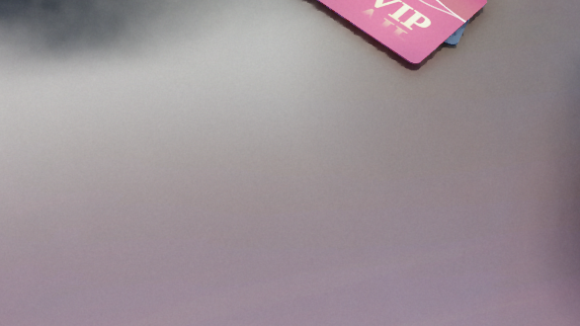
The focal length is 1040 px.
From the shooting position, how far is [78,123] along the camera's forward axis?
0.400 meters

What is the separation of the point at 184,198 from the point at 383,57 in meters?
0.110

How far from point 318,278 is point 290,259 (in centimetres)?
1.2

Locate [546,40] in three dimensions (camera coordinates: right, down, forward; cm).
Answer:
(10.9, -5.2, 45.6)

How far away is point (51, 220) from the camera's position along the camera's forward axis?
374 millimetres

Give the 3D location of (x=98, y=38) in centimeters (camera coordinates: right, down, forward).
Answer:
(-8.0, -5.2, 42.7)

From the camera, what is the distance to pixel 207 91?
0.418 metres

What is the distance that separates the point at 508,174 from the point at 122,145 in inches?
5.84

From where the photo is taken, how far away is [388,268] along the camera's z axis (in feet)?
1.249

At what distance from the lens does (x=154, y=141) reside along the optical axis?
1.312ft

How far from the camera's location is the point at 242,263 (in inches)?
14.73

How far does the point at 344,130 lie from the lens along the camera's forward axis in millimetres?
415

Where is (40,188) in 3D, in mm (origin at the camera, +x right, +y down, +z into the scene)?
(-93, 10, 381)

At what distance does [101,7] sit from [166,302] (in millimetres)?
143

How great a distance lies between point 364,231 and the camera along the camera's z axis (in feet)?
1.274

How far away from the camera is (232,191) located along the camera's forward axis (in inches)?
15.41
